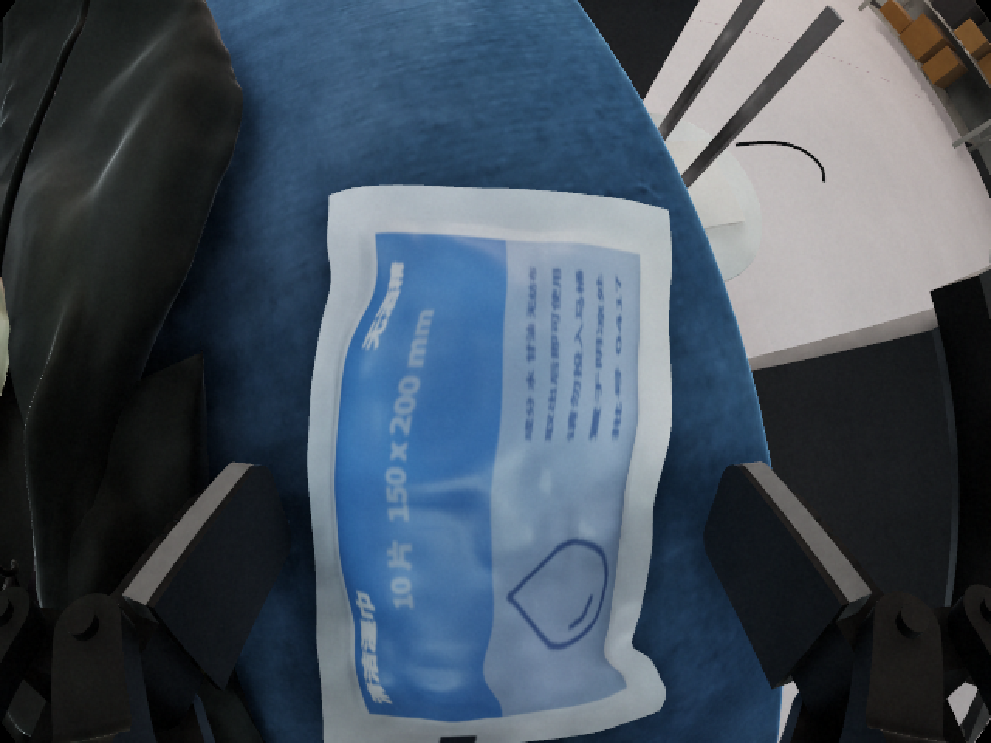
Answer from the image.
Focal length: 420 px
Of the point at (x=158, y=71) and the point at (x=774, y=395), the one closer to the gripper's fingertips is the point at (x=158, y=71).
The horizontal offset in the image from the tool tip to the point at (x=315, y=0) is 65 mm left.
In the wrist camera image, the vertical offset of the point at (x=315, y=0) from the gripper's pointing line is 137 mm up.
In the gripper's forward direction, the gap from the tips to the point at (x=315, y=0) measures 75 mm.
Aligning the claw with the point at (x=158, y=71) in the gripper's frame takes 78 mm left and 94 mm up.
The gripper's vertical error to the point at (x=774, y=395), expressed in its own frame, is 44 mm down.
